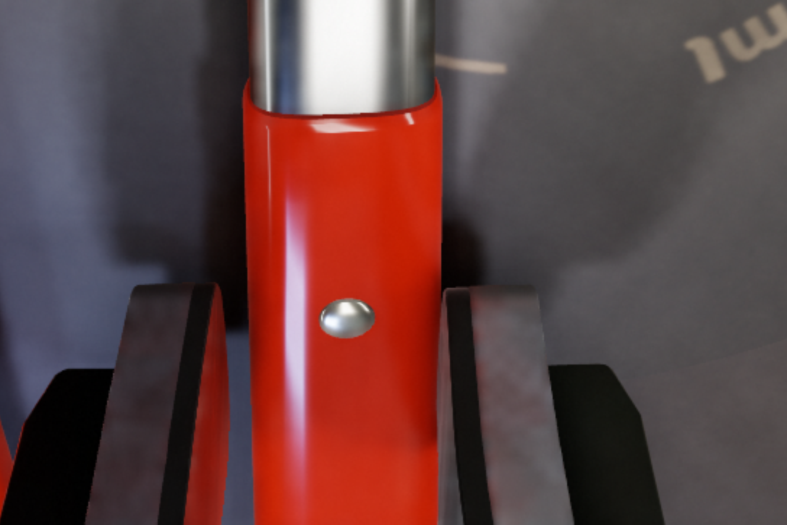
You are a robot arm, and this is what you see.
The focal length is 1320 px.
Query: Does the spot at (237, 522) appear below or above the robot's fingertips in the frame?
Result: below
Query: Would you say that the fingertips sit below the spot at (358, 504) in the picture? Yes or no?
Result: no
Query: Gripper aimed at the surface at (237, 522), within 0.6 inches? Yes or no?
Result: no
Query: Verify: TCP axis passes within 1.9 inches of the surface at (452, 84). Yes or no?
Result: yes
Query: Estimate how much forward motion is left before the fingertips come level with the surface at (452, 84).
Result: 0.2 inches
